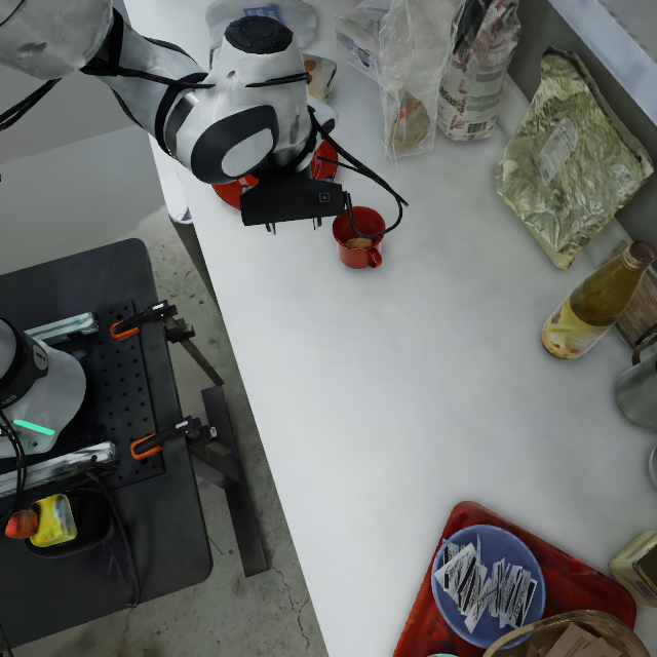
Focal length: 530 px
Operator: Could you figure out which of the clamp near 181,333 and the syrup bottle near 603,303 is farther away?
Robot: The clamp lies farther out.
Operator: how much further back is the foil bag near 561,152 compared to the blue bowl near 482,591
Robot: It's 20.2 cm farther away.
Operator: Tell me the distance between the camera and the emergency stop button near 64,512.
Robot: Around 69.2 cm.
Operator: Camera-to-point 17,403 range?
Robot: It's about 69.9 cm away.
Operator: Say how far the foil bag near 561,152 is from the blue bowl near 482,591.
Robot: Close to 67.7 cm.
Operator: Need the farther of point 137,584 and point 133,211 from the camera.
Robot: Point 133,211.
